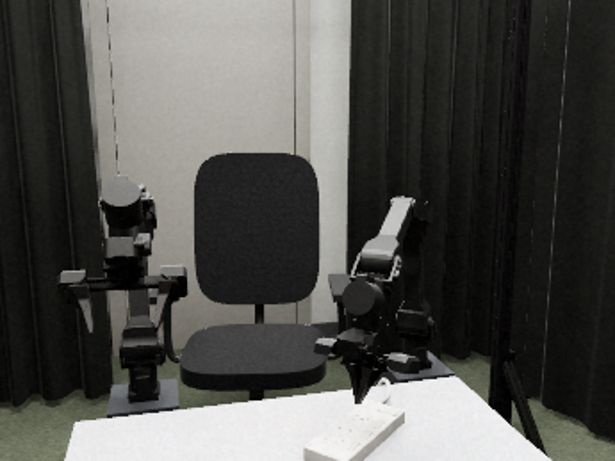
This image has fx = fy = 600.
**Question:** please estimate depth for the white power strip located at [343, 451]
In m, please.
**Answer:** 1.01 metres

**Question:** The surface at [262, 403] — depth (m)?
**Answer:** 1.24 metres

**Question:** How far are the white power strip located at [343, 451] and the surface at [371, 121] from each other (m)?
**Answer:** 1.98 metres

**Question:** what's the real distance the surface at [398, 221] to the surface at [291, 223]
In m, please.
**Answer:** 1.09 metres

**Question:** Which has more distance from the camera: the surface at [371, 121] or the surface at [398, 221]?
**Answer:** the surface at [371, 121]

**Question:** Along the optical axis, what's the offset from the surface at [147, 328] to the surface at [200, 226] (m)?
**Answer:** 0.99 metres

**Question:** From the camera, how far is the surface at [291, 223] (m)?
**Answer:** 2.22 metres

